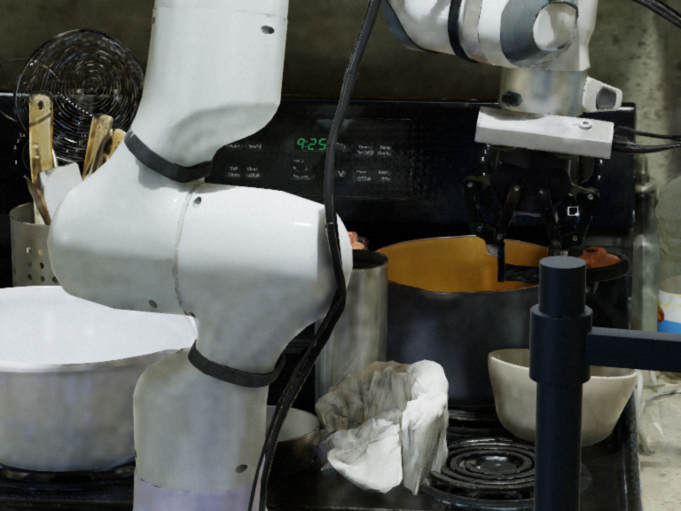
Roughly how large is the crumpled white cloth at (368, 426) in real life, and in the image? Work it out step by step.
True span ≈ 13.2 cm
Edge pixels: (322, 425), (446, 428)
Span in the image = √((446 − 322)² + (428 − 425)²) = 124 px
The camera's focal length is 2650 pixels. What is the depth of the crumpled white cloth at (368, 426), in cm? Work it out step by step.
Distance = focal length × true span ÷ span in the image = 2650 × 13.2 ÷ 124 = 282.1 cm
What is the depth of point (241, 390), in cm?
217.2
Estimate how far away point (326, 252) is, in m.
2.125
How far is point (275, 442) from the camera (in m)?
2.144
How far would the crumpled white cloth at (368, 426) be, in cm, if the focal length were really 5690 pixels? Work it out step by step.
Distance = focal length × true span ÷ span in the image = 5690 × 13.2 ÷ 124 = 605.7 cm
